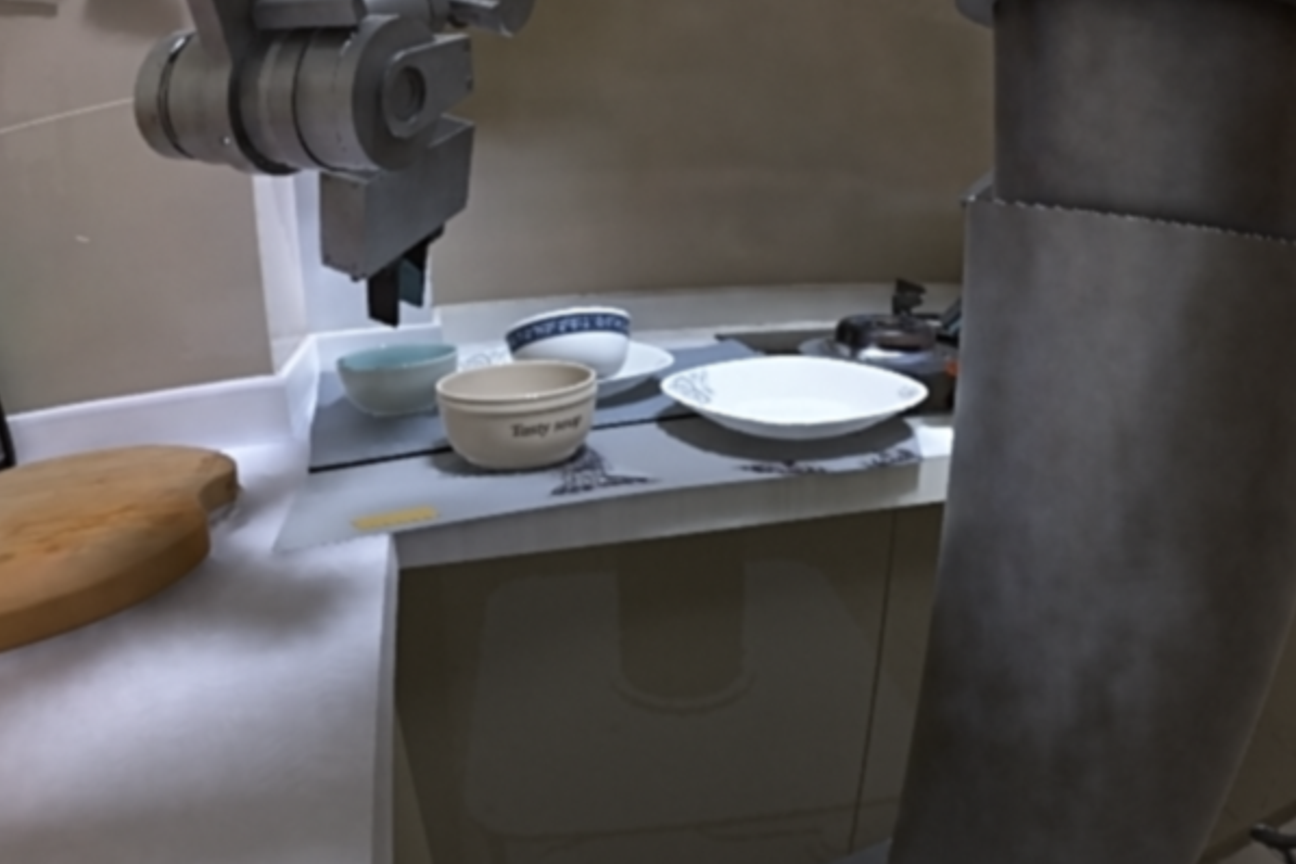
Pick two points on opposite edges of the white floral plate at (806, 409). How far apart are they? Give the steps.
Actual span ≈ 21.4 cm
Edges: (668, 397), (924, 397)
Span in the image = 924 - 668 = 256 px
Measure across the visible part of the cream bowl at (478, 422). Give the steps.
Actual span ≈ 11.5 cm
Edges: (441, 414), (594, 414)
Span in the image = 594 - 441 = 153 px
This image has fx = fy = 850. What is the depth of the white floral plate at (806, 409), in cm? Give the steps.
Depth = focal length · actual span / span in the image = 850 · 21.4 / 256 = 71.1 cm
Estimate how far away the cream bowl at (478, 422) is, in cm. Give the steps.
Depth = focal length · actual span / span in the image = 850 · 11.5 / 153 = 63.9 cm
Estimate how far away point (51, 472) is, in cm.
61.0
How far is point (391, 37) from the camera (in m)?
0.28
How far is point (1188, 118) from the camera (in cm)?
19.1
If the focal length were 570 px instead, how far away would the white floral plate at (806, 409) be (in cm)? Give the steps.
Depth = focal length · actual span / span in the image = 570 · 21.4 / 256 = 47.6 cm
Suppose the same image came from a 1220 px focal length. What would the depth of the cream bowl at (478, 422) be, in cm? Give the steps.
Depth = focal length · actual span / span in the image = 1220 · 11.5 / 153 = 91.7 cm
